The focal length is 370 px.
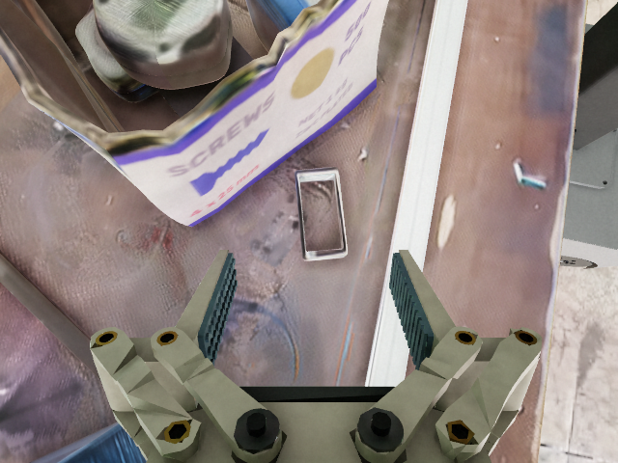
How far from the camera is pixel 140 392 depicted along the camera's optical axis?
9.7 cm

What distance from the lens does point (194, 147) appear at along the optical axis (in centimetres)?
14.2

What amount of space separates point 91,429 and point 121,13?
0.23 meters

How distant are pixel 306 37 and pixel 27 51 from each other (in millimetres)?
114

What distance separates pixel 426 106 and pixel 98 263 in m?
0.23

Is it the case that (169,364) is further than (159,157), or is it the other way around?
(159,157)

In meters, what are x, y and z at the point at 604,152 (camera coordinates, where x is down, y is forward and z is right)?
(-0.162, 0.773, 0.610)

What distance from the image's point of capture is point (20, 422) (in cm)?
21.8

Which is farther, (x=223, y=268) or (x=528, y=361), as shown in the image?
(x=223, y=268)

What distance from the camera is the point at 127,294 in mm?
229

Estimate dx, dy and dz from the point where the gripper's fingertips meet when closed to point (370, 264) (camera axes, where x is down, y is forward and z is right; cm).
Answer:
(0.8, 4.4, 3.5)

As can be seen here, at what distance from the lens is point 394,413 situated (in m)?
0.09

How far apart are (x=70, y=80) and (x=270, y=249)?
5.35 inches

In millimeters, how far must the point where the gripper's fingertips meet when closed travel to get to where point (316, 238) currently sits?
49

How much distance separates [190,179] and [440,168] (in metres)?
0.16

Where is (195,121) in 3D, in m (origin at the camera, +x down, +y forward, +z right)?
(-0.038, 0.130, -0.039)

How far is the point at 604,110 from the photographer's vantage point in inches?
24.89

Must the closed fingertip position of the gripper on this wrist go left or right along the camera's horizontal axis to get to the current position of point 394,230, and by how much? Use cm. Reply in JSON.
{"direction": "right", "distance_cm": 5.0}

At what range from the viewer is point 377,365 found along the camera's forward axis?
0.21 metres

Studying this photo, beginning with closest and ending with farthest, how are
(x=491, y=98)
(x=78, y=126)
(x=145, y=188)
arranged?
(x=78, y=126) < (x=145, y=188) < (x=491, y=98)

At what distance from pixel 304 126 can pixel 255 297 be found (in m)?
0.10

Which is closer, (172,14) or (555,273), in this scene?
(172,14)

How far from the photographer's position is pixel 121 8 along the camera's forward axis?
189 millimetres

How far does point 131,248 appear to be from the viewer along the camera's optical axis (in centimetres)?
23.4

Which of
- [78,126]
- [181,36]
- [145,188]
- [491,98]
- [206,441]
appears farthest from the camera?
[491,98]

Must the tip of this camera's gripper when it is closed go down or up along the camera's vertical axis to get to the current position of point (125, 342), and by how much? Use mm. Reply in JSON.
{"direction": "down", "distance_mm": 20}

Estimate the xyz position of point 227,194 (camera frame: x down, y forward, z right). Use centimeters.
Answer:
(-2.2, 21.8, -4.8)
